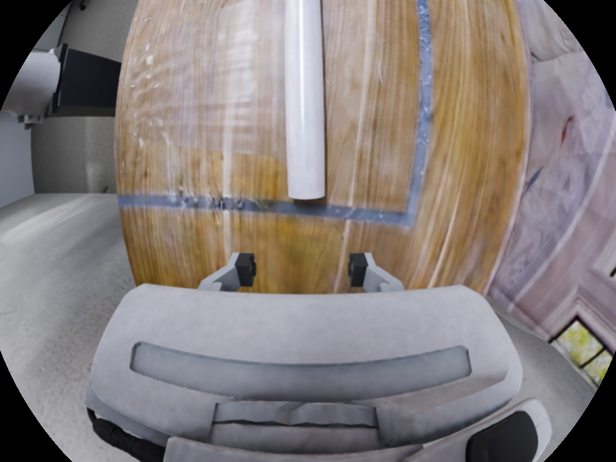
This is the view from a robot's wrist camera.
What is the forward (approach-axis) distance from the jaw tips to the plastic film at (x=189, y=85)?
18.3 centimetres in the pointing direction.
Forward gap along the approach axis between gripper tips and the point at (x=199, y=250)?
Around 14.4 centimetres forward.
Shift needed to aim at the plastic film, excluding any forward motion?
Needs 15.9 centimetres left and 15.1 centimetres up to point at the plastic film.
Exercise: find the lateral displacement from the fingertips to the point at (x=412, y=251).
It's 16.9 centimetres right.
In the wrist-mounted camera's picture, how far above or below the tool's aim does the point at (x=406, y=85) appear?
Moving 14.5 centimetres up aligns it.
